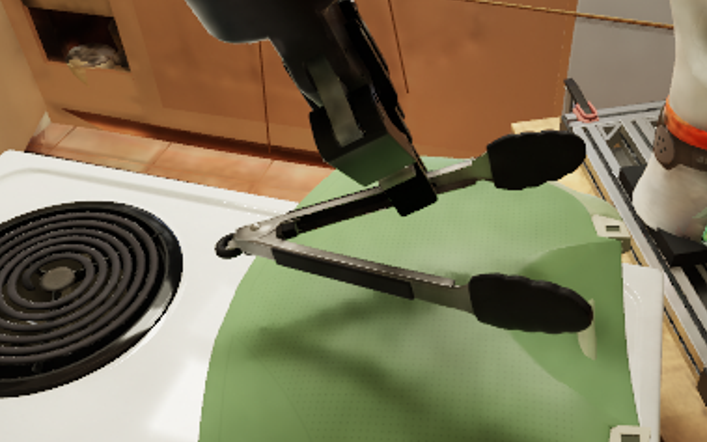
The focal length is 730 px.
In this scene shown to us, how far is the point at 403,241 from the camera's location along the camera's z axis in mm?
408

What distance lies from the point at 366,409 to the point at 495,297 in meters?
0.085

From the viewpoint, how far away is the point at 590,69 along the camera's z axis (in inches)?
69.78

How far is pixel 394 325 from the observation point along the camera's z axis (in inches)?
14.37

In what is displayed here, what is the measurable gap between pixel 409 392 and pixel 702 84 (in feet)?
1.915

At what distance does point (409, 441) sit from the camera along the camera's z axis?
32.3 centimetres

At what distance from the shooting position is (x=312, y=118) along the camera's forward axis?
283 mm

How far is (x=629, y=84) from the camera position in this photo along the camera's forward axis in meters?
1.765

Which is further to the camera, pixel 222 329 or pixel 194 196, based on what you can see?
pixel 194 196

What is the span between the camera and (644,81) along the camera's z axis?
174.5 centimetres

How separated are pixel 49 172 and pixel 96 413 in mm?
346

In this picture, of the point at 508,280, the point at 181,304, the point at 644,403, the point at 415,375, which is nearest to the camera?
the point at 508,280

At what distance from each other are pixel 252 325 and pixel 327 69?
0.167 metres

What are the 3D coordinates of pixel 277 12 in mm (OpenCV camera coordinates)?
(-27, -75, 265)

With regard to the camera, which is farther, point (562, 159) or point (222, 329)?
point (222, 329)

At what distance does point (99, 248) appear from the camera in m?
0.804

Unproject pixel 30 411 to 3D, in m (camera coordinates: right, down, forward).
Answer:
(-0.264, 0.156, 0.645)
